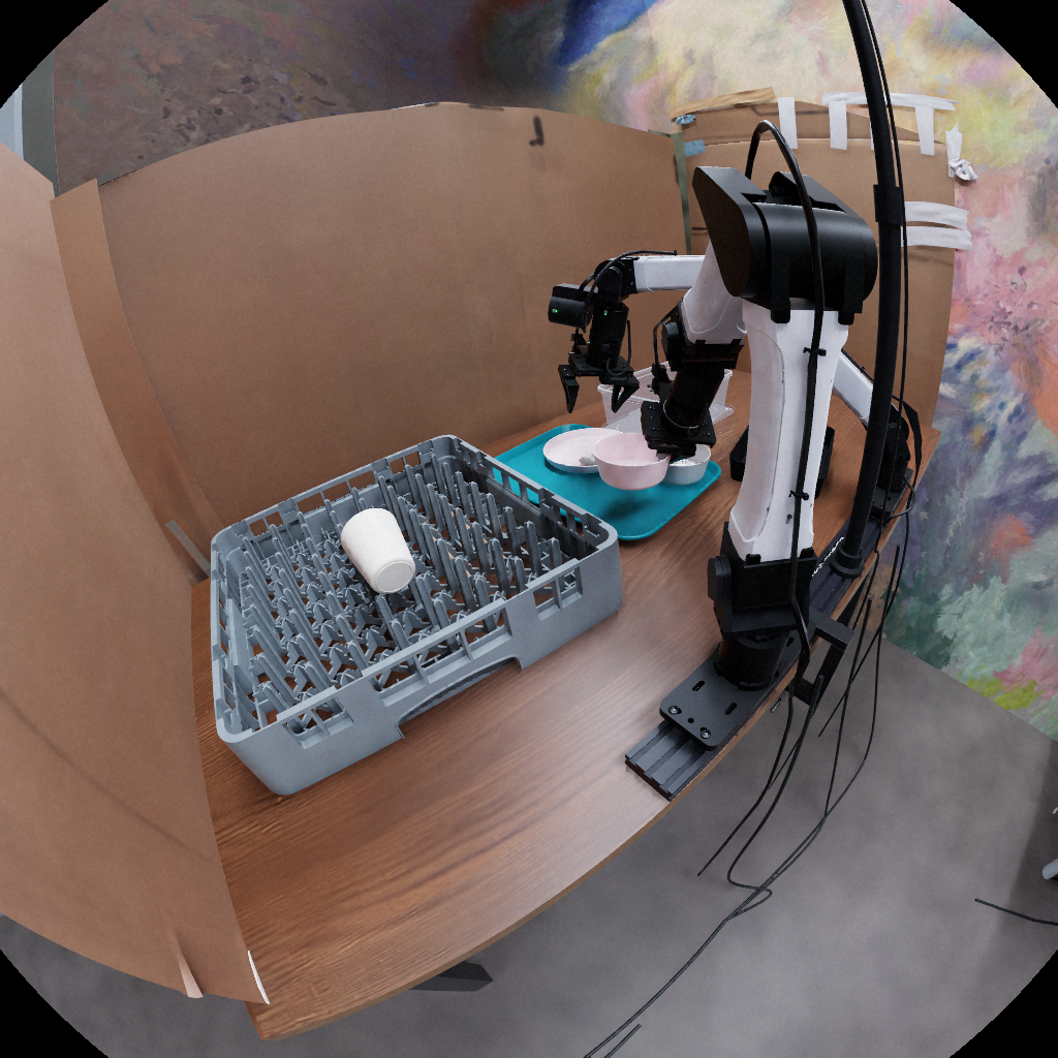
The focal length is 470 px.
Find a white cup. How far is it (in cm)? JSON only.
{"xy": [386, 553], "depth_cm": 49.9}
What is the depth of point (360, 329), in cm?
78.0
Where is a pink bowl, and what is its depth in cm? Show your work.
Pixel: (636, 467)
Edge pixels: (595, 461), (669, 461)
Size in the image = 669 - 595 = 74 px
True size: about 10.7 cm
Distance from the camera = focal length * true size / size in the image = 470 * 10.7 / 74 = 68.0 cm
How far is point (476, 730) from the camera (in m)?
0.46
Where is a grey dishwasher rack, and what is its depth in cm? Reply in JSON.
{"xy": [599, 576], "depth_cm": 53.0}
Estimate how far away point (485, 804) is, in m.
0.38
